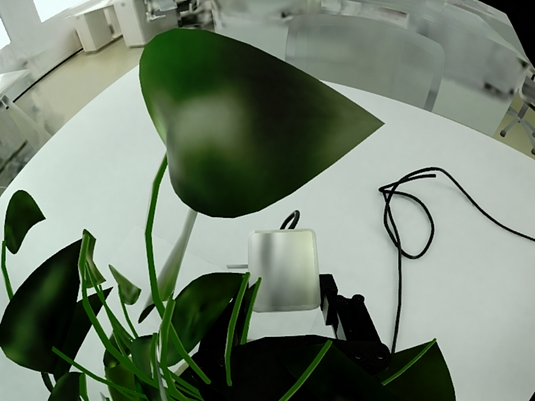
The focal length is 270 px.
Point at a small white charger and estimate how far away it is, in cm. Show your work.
Pixel: (297, 262)
Edges: (271, 229), (275, 312)
Apparent size = √((275 − 271)² + (312 − 229)²) = 83 px
Actual size ≈ 5.4 cm
Depth = focal length × actual size / apparent size = 270 × 5.4 / 83 = 17.6 cm
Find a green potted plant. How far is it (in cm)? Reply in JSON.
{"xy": [228, 92], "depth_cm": 3.7}
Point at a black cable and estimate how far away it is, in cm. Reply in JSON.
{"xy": [399, 301], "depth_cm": 28.1}
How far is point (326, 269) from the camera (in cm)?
32.6
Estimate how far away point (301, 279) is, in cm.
16.0
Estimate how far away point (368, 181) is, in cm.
40.7
